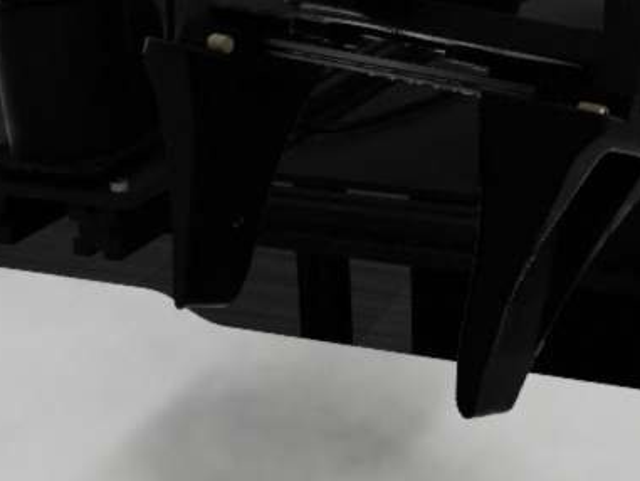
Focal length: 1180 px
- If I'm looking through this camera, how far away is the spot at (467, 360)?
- 277 mm.
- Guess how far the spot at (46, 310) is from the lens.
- 516 mm.
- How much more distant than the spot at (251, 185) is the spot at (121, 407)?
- 90 mm.
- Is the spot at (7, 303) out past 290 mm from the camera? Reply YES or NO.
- YES.
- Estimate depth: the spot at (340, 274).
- 883 mm.
